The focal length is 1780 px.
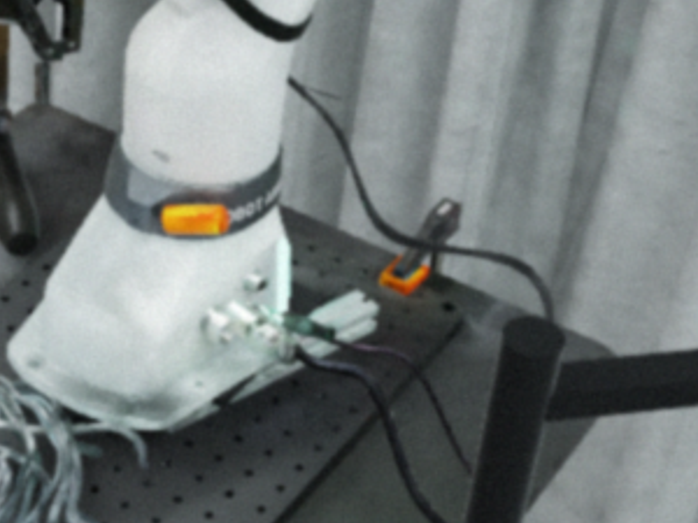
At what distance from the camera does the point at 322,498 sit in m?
1.240

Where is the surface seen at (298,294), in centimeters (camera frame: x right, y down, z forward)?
(-3.8, 2.5, 135.5)

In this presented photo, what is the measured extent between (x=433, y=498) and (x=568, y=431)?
0.437 feet

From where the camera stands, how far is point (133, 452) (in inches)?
48.63

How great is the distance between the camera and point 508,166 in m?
1.879

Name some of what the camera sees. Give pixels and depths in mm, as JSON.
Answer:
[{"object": "black cylinder", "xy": [15, 219], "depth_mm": 1406}]

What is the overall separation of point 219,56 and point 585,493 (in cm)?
91.3

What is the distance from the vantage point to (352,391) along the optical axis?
1.311m

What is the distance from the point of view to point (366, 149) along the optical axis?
1804mm

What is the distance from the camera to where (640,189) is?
5.651 ft

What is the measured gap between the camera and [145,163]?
1.220m

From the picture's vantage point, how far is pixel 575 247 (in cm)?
198.2

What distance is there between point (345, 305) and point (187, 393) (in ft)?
0.551

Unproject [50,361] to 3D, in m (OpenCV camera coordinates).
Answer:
(-0.211, 0.071, 1.252)

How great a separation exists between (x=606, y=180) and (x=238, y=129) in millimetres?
633

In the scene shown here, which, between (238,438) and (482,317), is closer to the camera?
(238,438)
